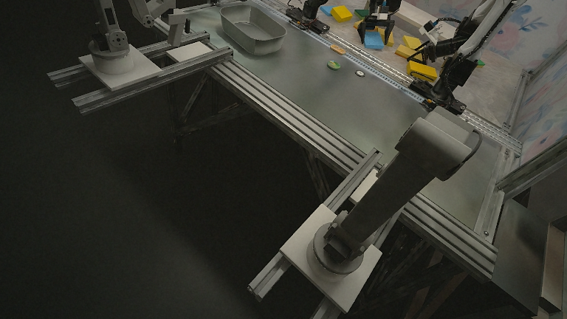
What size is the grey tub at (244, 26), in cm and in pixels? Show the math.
Physical span: about 24.8 cm
Opposite edges: (222, 7), (279, 48)
Span in the image = sqrt((279 - 222)^2 + (48 - 7)^2) = 70 px
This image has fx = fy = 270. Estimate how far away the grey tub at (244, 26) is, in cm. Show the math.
Distance = focal length * physical span / span in the image = 270 * 24.8 / 70 = 95.7 cm
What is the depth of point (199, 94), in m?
1.30
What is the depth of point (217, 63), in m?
0.82
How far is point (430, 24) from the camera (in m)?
1.02
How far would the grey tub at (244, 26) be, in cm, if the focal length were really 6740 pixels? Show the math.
Distance = focal length * physical span / span in the image = 6740 * 24.8 / 70 = 2387.9 cm
